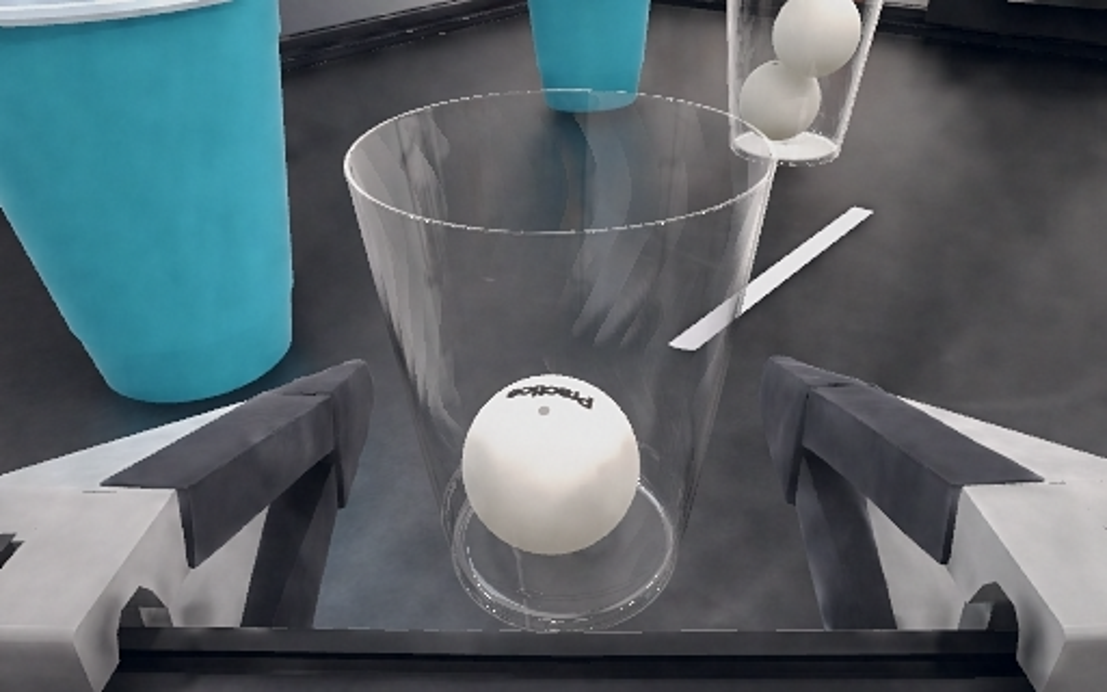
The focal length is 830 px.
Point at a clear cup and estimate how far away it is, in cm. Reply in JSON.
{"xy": [580, 431], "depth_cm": 14.0}
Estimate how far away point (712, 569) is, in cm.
19.2
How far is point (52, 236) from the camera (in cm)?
21.1
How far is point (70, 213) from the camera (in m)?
0.205
